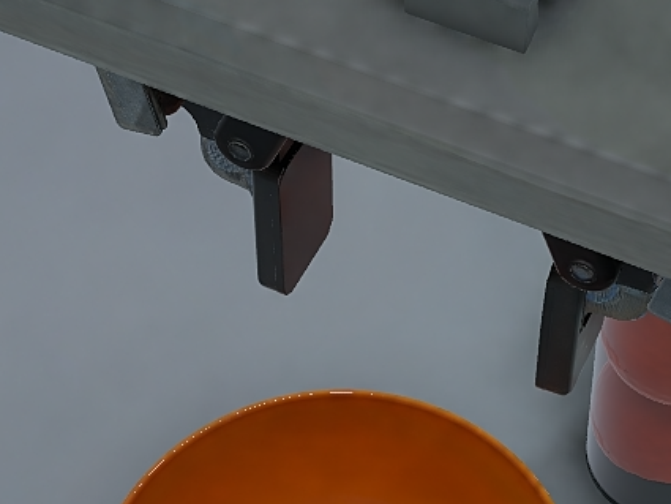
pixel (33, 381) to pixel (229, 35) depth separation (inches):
14.4
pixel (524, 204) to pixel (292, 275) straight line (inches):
7.8
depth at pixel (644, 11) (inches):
8.6
